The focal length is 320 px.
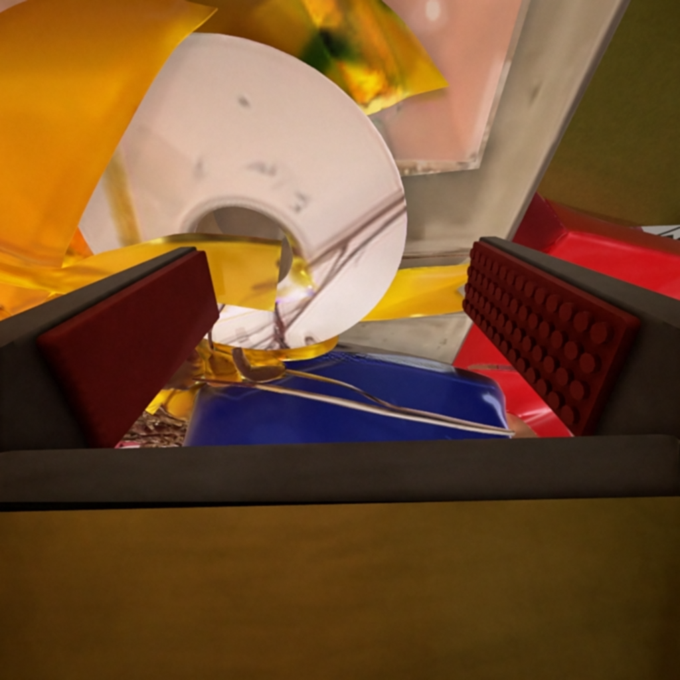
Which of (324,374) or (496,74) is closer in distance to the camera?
(496,74)

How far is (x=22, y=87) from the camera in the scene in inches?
2.77

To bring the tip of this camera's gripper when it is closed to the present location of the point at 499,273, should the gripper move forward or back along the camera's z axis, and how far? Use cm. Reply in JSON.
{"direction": "back", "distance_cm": 3.1}

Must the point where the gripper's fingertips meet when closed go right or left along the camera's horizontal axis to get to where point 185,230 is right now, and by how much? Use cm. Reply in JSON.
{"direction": "left", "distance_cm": 5.1}

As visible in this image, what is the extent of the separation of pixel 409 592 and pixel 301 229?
10.3 cm

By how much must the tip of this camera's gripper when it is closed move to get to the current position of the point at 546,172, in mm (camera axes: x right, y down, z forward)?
(272, -197, 317)

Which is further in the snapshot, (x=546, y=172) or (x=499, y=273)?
(x=546, y=172)

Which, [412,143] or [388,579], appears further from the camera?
[412,143]

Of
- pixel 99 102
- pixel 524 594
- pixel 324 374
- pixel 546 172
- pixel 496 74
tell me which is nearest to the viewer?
pixel 524 594

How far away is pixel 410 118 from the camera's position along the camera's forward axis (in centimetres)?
10.5

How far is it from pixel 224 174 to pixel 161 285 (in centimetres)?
4.3

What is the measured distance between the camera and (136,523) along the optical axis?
0.062 ft

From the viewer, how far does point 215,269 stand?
112mm

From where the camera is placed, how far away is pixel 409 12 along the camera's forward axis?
0.086 metres

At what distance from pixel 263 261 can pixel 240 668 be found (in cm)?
11.0

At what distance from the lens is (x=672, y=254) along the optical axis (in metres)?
0.375

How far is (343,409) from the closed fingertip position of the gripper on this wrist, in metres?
0.093

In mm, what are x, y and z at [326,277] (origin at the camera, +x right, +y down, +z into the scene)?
(-5, -23, 121)

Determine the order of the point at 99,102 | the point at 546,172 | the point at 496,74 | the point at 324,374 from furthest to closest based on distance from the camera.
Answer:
1. the point at 546,172
2. the point at 324,374
3. the point at 496,74
4. the point at 99,102

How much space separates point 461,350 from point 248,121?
497mm

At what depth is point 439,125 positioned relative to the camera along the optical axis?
0.349 feet

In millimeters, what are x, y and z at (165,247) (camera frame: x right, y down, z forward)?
(-57, -30, 105)

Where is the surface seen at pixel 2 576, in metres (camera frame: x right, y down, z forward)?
(-0.017, 0.012, 0.017)

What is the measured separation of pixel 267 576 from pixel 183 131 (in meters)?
0.103

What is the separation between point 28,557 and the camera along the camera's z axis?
0.057 feet

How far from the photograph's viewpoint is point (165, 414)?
0.739ft

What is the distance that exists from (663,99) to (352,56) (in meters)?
0.495
